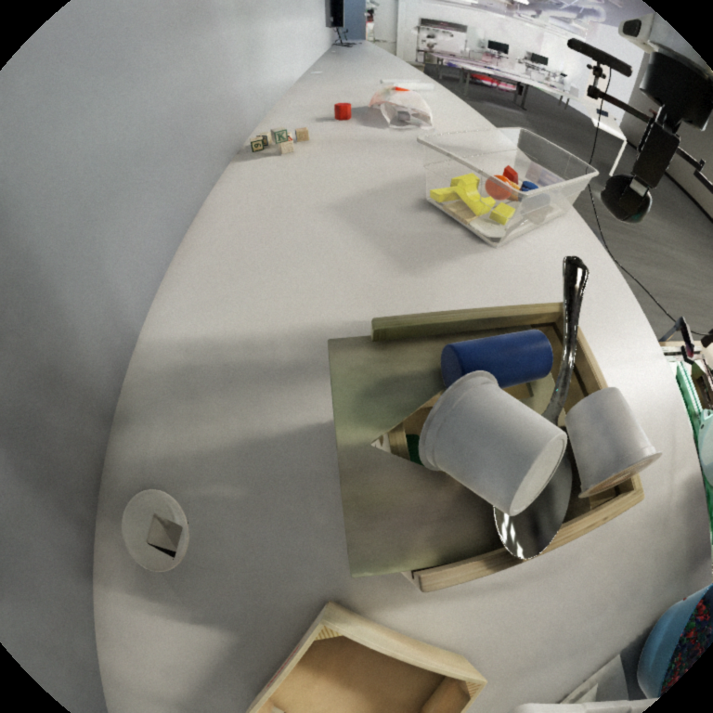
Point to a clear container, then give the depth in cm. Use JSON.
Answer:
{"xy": [460, 179], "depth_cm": 38.7}

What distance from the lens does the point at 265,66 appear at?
696 millimetres

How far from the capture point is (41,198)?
152 millimetres

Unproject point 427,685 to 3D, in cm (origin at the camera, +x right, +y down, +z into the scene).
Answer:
(6.0, 27.6, 15.5)

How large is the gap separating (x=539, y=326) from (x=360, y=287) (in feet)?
0.75

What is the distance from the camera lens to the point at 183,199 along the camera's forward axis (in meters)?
0.42

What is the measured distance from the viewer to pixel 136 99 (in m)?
0.24

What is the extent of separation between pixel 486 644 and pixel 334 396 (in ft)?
0.86

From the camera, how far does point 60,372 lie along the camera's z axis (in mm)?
204

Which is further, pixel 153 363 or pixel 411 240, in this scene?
pixel 411 240

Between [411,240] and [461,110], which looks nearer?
[411,240]

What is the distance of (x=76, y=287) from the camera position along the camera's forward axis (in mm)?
222

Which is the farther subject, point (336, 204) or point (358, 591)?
point (336, 204)

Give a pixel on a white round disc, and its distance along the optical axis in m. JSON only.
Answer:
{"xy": [144, 537], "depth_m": 0.218}

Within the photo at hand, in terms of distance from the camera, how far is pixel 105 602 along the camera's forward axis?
0.17 metres

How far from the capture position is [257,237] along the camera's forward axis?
431 mm

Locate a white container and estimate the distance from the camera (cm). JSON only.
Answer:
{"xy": [625, 453], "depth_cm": 10.1}

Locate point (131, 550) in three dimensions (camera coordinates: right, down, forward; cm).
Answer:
(-21.8, 18.7, 20.9)

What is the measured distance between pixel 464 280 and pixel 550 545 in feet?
1.10

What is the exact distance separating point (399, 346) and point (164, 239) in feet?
1.34
